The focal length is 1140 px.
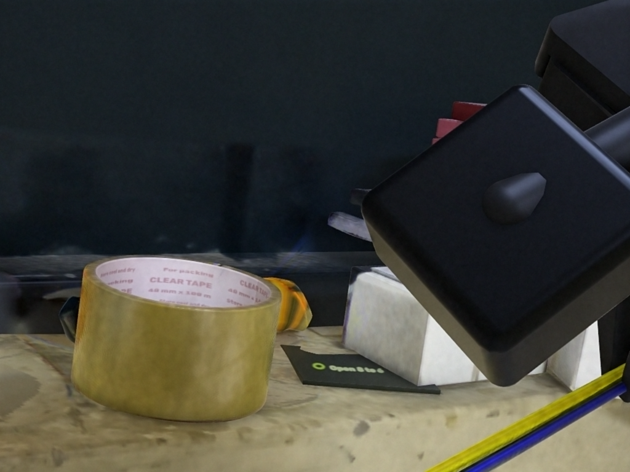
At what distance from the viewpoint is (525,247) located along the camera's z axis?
20.0cm

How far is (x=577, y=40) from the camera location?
26.5cm

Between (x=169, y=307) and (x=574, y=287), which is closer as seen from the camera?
(x=574, y=287)

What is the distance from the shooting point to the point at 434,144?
216mm

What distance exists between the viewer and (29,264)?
1.930 feet

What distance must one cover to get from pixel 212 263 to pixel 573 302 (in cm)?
35.9

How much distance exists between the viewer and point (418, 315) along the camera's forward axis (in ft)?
1.86

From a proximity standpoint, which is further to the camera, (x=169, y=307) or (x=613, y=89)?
(x=169, y=307)

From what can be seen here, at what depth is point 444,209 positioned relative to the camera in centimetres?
20.7

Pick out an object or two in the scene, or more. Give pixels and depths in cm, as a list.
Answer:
- pale grey bar [357,230]: 67.8 cm
- tape roll [158,321]: 46.5 cm
- black card [328,369]: 57.7 cm

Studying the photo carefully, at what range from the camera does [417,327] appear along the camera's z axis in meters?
0.57

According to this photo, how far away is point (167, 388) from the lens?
18.52 inches

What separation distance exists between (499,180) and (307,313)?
1.410 ft

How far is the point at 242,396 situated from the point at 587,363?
20.5cm

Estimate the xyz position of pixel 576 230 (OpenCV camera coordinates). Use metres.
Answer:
(0.046, -0.001, 0.199)

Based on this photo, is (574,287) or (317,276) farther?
(317,276)

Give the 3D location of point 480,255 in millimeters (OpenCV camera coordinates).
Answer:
(29, 4, 201)

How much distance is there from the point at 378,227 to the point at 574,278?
0.04 m
